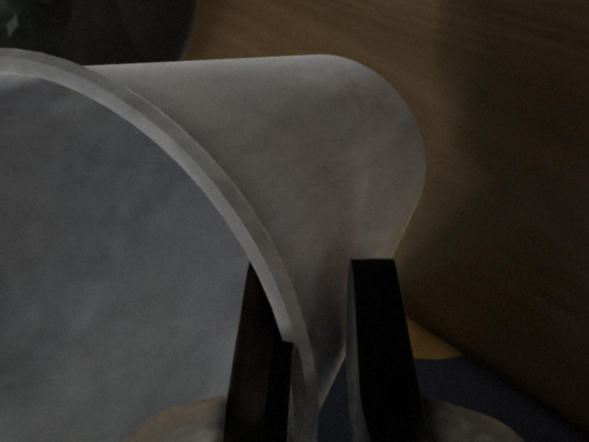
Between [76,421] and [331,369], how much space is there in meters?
0.065

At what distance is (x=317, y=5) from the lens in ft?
0.822

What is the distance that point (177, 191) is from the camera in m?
0.181

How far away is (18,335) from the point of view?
0.461 ft

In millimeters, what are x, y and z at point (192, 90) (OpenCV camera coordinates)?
(-16, -20, 102)

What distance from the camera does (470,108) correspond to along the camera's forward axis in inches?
8.00

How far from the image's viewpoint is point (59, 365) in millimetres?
144

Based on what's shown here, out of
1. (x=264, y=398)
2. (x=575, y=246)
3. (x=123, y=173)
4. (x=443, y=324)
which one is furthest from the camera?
(x=443, y=324)

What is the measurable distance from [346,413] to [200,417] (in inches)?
4.94

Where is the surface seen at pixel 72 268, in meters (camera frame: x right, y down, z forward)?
(-0.052, 0.011, 0.153)

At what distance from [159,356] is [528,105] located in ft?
0.405

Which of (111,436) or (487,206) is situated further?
(487,206)

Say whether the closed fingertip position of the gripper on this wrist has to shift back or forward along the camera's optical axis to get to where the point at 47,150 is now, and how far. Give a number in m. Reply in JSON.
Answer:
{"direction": "forward", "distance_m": 0.036}

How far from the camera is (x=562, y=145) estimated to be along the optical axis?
0.180 m

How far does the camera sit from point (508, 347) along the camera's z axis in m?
0.212

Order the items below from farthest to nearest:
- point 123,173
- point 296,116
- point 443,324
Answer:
point 443,324, point 123,173, point 296,116

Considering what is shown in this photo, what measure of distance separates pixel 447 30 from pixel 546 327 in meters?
0.098

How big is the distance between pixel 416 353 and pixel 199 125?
15.7 centimetres

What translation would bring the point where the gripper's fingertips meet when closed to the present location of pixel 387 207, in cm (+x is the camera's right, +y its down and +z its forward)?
(1.5, -1.6, 3.3)

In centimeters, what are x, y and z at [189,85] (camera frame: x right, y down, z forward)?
(-1.7, -2.1, 10.3)

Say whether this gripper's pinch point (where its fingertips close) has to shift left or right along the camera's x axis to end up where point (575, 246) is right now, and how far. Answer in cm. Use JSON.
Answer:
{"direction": "right", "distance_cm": 7.6}

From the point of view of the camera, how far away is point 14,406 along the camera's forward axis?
0.134 m

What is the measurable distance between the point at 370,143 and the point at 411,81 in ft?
0.304

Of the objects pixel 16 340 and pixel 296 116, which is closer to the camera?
pixel 296 116

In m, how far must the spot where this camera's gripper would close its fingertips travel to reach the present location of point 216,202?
0.031

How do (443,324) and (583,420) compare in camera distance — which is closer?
(583,420)

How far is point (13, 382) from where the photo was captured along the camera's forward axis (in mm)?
136
